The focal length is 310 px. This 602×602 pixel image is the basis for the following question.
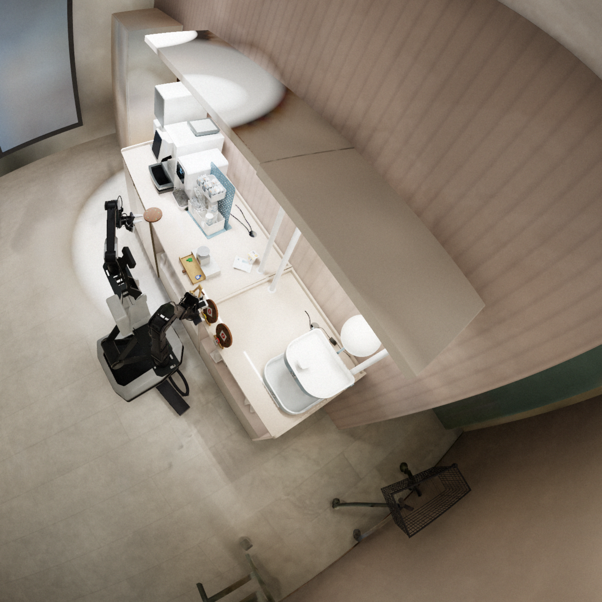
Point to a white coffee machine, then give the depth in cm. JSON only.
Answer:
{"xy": [200, 140], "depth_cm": 184.3}

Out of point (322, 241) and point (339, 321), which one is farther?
point (339, 321)

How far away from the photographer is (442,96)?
0.814 meters

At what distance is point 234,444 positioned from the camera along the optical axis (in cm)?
224.7

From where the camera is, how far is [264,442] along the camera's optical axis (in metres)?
2.321

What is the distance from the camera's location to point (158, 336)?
4.010 feet

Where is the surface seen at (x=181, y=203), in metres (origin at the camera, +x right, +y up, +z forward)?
(-0.845, 0.692, 2.018)

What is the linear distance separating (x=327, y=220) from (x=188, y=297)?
0.835 m

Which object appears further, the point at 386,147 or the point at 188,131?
the point at 188,131

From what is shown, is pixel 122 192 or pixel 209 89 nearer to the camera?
pixel 209 89

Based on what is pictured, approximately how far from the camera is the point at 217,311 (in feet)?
5.322

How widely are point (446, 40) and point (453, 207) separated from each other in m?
0.605

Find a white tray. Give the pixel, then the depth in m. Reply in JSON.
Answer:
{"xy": [336, 379], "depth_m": 1.581}

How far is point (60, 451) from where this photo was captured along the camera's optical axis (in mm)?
1734

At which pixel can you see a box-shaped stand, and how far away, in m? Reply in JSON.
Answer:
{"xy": [201, 267], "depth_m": 1.824}

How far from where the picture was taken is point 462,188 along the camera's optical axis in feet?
3.047

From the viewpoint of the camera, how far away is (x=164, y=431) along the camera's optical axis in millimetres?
2118

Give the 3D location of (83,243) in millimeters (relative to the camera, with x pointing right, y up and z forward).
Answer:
(-2194, 581, 2565)

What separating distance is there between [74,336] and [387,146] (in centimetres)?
270.8

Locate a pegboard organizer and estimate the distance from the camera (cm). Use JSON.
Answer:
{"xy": [200, 217], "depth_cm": 192.7}

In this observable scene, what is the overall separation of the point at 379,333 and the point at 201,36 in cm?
220.5
